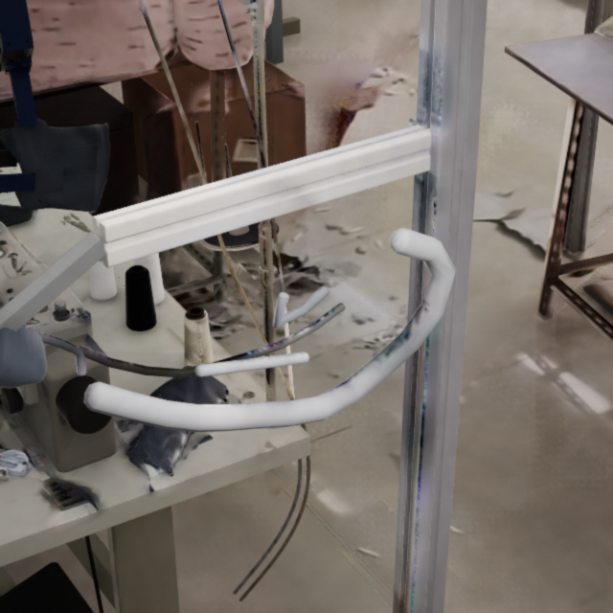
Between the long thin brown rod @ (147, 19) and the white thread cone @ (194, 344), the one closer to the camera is the long thin brown rod.
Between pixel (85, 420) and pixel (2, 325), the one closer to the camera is pixel (2, 325).
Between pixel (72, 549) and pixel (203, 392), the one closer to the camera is pixel (203, 392).
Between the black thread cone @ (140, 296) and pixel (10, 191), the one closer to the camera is pixel (10, 191).
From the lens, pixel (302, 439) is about 2.30 meters away.
